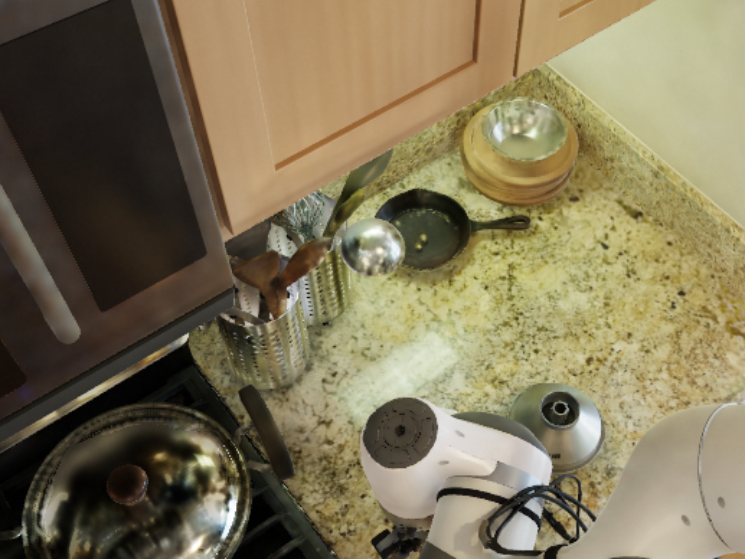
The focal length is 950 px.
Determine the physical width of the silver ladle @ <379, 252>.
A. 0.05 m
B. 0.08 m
B
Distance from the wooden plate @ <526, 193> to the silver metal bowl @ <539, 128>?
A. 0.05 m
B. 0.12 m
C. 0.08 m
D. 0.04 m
B
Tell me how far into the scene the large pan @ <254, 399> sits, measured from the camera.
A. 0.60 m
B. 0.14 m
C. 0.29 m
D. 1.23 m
D
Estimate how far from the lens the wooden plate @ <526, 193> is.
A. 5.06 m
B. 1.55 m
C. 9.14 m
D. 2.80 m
B
